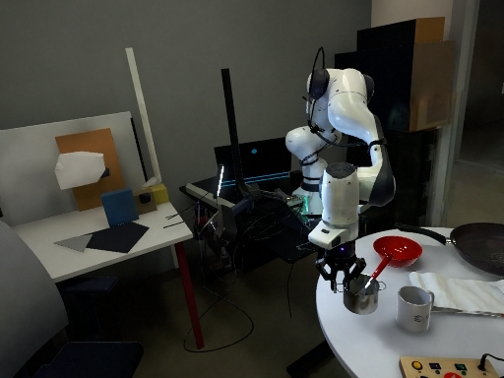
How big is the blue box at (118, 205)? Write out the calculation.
True span: about 18.0 cm
Opposite edges: (115, 191), (124, 223)
Span in pixels = sqrt((124 - 115)^2 + (223 - 191)^2) = 33 px
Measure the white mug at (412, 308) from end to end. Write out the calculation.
True span: about 12.4 cm
Opposite edges: (408, 331), (418, 286)
Span in pixels = sqrt((418 - 408)^2 + (331 - 286)^2) = 46 px
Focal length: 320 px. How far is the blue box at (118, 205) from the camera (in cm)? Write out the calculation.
Distance = focal length * true span / span in pixels = 320 * 18.0 / 33 = 174.5 cm
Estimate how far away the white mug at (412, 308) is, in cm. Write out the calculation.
Distance = focal length * true span / span in pixels = 320 * 12.4 / 46 = 86.3 cm
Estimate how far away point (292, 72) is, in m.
2.376
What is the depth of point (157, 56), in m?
1.940
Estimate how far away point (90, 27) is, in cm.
174.8
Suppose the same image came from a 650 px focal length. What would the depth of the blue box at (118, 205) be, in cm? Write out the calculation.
Distance = focal length * true span / span in pixels = 650 * 18.0 / 33 = 354.5 cm
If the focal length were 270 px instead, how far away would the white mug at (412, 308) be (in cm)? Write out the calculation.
Distance = focal length * true span / span in pixels = 270 * 12.4 / 46 = 72.8 cm
